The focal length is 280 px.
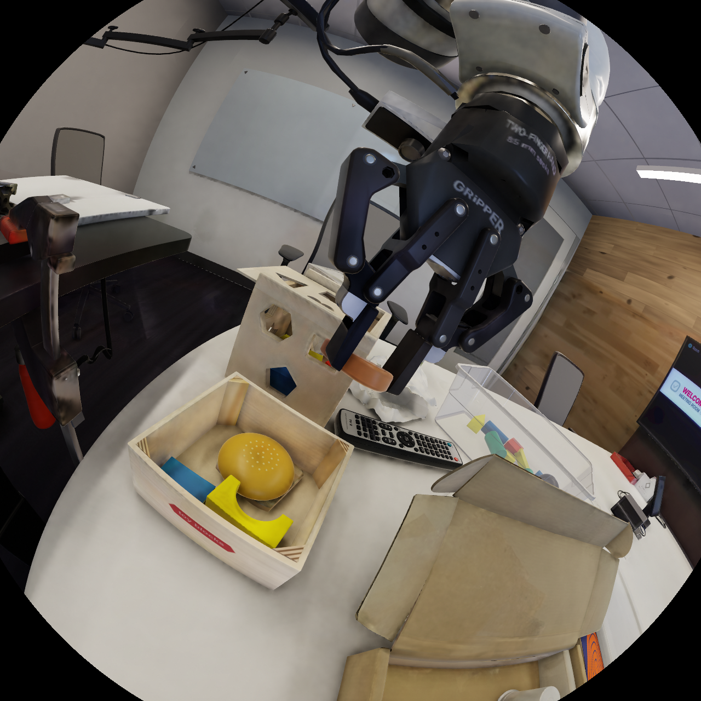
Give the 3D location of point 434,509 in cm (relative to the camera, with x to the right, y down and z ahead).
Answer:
(5.3, 10.2, 15.4)

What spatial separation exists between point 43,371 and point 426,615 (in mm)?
279

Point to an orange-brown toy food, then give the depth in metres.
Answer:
(378,375), 0.131 metres

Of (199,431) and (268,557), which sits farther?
(199,431)

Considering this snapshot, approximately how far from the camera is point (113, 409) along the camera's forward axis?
2.819ft

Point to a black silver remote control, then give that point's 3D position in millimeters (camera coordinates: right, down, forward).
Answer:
(371, 431), at (27, 102, 343)

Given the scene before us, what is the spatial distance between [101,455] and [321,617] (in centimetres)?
21.6

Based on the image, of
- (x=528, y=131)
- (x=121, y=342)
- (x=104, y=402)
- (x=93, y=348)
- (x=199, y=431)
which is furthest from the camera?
(x=121, y=342)

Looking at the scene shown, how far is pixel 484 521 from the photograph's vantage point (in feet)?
0.536

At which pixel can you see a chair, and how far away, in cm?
[556, 406], 136.3 cm

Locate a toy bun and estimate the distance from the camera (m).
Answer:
(262,472), 0.207 m

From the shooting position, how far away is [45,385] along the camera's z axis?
0.095 metres

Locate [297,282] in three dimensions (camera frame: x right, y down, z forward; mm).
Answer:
(-70, -89, 359)

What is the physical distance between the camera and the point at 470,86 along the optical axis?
99 millimetres

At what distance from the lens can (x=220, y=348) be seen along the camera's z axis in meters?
0.373

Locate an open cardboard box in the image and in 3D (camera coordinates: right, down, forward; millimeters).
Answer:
[545, 571], at (170, 192, 147)

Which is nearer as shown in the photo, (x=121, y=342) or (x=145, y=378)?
(x=145, y=378)

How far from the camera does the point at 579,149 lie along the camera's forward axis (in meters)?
0.088

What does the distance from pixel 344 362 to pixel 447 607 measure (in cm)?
18.0

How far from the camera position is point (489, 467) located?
156 millimetres

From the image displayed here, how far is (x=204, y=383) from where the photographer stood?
0.986 ft

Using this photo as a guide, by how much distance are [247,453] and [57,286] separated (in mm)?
187
